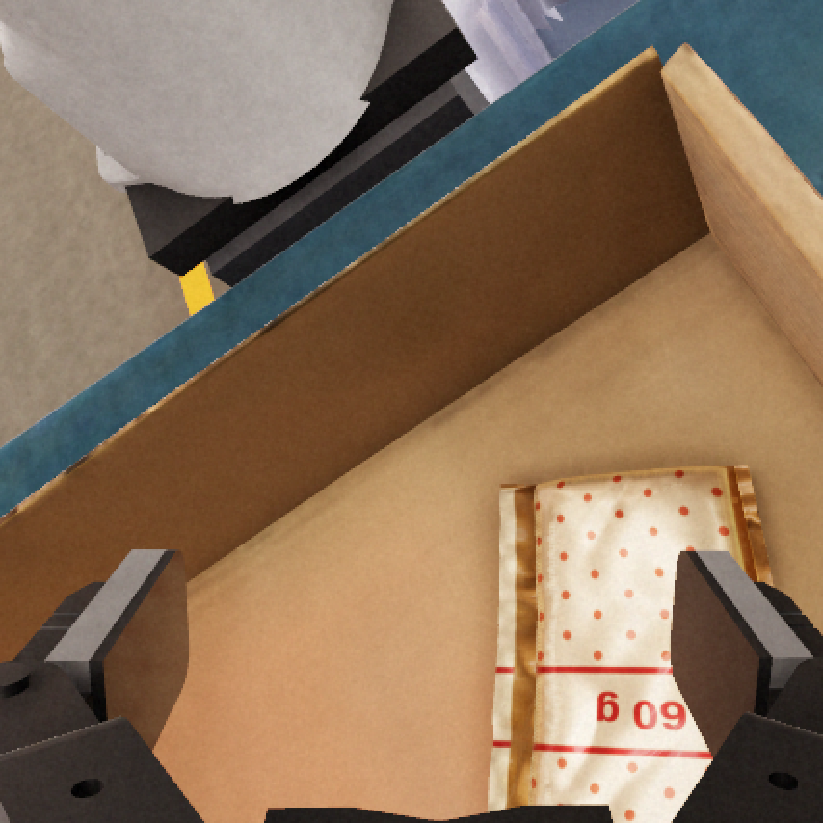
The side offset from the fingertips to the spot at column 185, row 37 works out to 3.5 inches to the left.
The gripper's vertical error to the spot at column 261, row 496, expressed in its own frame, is 2.1 inches down.
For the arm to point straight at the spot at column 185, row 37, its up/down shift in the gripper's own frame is 4.5 inches up.
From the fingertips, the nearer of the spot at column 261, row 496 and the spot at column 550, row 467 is the spot at column 550, row 467.
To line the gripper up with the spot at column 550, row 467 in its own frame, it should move 1.7 inches to the right and 1.4 inches down.
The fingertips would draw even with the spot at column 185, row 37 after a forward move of 9.5 inches.
